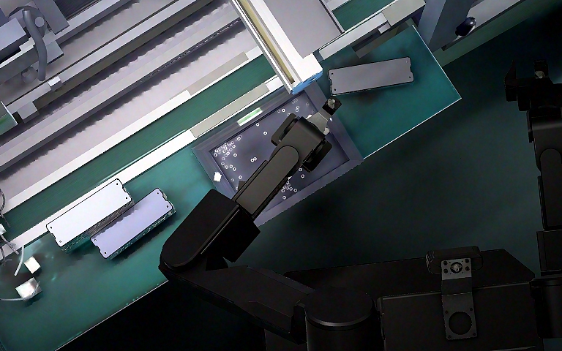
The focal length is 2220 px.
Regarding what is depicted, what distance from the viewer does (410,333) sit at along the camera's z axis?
12.416 feet

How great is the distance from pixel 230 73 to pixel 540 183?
2.146 feet

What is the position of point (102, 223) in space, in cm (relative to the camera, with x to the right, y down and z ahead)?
(-34.2, 9.2, 426.7)

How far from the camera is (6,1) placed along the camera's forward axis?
4543 mm

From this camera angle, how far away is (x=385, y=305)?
378.9 centimetres

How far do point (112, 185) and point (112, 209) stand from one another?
0.046 metres

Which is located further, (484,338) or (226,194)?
(226,194)

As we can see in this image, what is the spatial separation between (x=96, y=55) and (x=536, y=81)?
86.5 cm

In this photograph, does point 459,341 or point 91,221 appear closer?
point 459,341

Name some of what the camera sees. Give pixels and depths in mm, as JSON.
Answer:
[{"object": "notched rectangular plate", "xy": [383, 77], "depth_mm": 4384}, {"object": "white gantry beam", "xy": [268, 23], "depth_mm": 4089}]

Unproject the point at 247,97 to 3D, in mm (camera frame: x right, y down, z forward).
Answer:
(-66, -153, 4372)

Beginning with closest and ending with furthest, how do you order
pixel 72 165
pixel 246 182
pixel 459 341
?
pixel 459 341 < pixel 246 182 < pixel 72 165

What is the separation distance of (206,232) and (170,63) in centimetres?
52.7

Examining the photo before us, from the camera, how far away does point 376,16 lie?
440.7 centimetres

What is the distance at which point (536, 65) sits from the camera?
4202 millimetres

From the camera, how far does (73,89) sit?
442.6 cm

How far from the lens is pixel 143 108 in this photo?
14.848 feet

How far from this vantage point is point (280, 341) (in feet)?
15.895
